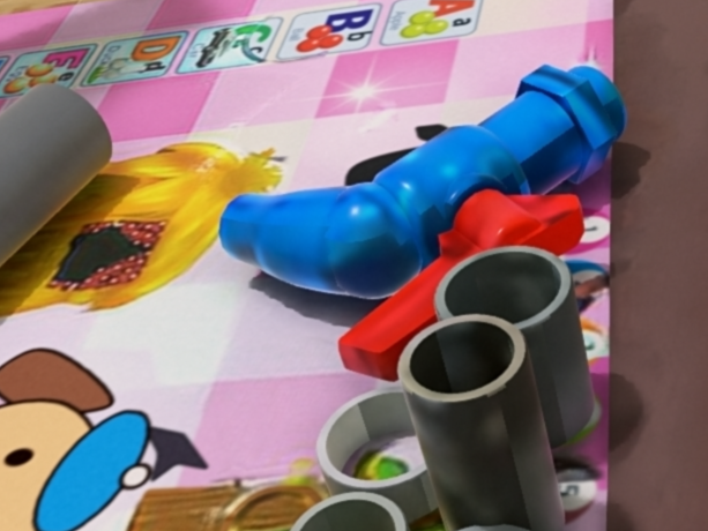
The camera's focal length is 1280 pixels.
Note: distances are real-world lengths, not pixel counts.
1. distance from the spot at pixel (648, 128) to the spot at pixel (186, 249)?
~5.3 inches.
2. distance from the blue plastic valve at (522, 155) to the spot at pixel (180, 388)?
~4.1 inches.
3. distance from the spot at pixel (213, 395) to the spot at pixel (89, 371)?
~1.6 inches.
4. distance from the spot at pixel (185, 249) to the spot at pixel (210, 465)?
~3.6 inches.
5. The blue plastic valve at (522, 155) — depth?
~12.6 inches.
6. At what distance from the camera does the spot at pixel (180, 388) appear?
~12.5 inches.
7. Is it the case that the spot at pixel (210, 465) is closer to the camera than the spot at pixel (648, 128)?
Yes.
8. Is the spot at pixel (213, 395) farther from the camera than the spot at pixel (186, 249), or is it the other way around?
The spot at pixel (186, 249).
